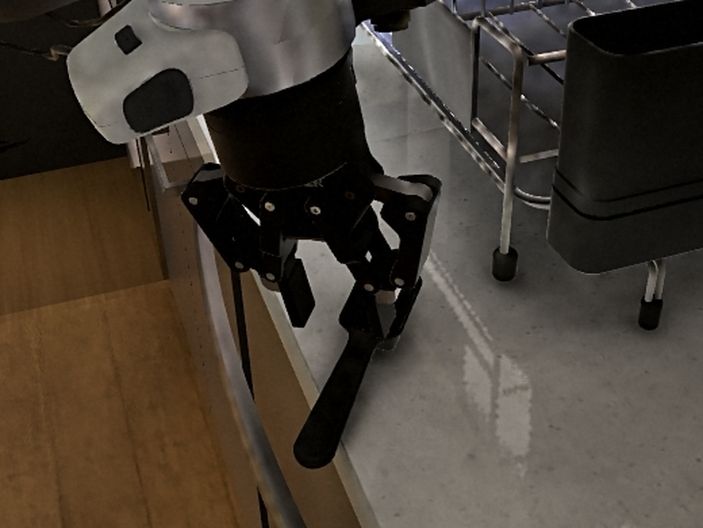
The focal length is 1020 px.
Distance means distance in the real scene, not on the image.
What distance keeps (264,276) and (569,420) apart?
0.630ft

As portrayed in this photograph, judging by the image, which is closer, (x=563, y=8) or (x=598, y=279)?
(x=598, y=279)

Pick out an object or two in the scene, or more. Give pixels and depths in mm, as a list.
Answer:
- dish rack (638, 65): 530 mm

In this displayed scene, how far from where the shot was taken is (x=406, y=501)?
1.788ft

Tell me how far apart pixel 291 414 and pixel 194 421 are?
102.7cm

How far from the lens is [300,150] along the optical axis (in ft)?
1.528

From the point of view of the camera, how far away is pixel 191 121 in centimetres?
93.3

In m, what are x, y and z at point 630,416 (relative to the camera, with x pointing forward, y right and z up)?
(0.591, 0.158, -0.086)

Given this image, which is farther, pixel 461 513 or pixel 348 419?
pixel 348 419

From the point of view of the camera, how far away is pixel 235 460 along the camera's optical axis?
57.22 inches

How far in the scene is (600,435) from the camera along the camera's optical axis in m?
0.580

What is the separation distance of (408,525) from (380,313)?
0.113 meters

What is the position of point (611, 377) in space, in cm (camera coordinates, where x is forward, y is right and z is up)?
(61.7, 15.4, -6.7)

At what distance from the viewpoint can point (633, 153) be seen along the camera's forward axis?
56.6cm

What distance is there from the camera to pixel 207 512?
170.7 cm

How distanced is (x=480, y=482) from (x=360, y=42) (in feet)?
3.227

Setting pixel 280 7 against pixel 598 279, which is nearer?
pixel 280 7

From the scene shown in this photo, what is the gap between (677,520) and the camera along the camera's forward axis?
53.2 centimetres
